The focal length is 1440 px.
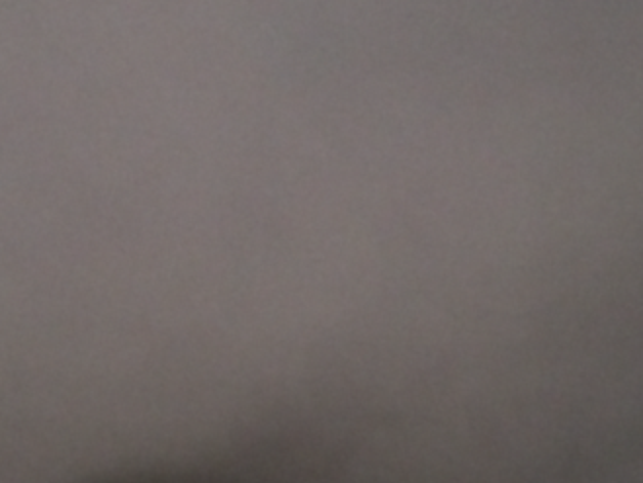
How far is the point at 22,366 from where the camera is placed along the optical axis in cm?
14.1

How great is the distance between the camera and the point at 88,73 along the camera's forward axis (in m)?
0.138

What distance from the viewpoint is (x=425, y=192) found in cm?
14.0

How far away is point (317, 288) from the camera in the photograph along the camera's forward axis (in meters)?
0.141

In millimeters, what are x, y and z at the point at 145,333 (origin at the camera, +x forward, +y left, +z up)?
(141, 17, -9)

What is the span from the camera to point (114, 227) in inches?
5.49

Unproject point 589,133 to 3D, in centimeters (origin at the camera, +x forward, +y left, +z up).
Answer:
(14.0, -2.5, 1.0)

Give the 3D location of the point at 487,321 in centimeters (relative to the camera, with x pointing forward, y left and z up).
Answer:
(14.2, -1.6, -0.8)

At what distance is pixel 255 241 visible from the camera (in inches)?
5.52

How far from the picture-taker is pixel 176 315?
141mm

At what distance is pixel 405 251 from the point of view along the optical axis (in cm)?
14.1

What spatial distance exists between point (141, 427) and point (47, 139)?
0.097 feet

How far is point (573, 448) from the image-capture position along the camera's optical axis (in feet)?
0.473
